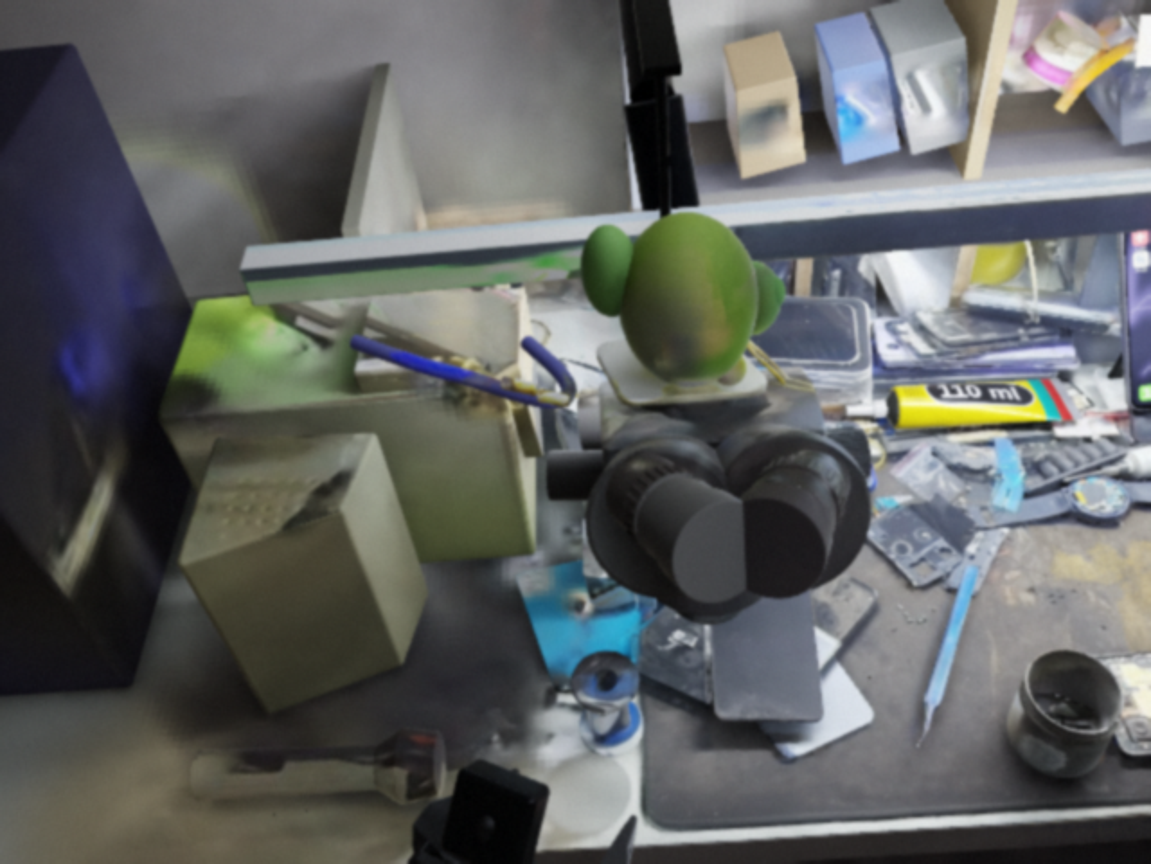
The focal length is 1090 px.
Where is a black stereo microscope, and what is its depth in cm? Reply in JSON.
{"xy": [750, 522], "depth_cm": 41.7}
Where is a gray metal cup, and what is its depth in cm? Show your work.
Pixel: (1090, 688)
Opposite edges: (1036, 770), (1092, 657)
Size in the image = √((1092 - 1036)² + (770 - 657)²) = 126 px
Actual size ≈ 7.9 cm
Distance from the camera = focal length · actual size / size in the image = 1090 · 7.9 / 126 = 68.3 cm
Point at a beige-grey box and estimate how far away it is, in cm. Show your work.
Pixel: (347, 562)
Opposite edges: (194, 592), (405, 522)
Size in the image = √((405 - 194)² + (592 - 522)²) = 222 px
Actual size ≈ 15.0 cm
Distance from the camera = focal length · actual size / size in the image = 1090 · 15.0 / 222 = 73.6 cm
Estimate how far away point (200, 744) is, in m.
0.754
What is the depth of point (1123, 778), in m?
0.678
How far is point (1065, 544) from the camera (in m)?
0.804
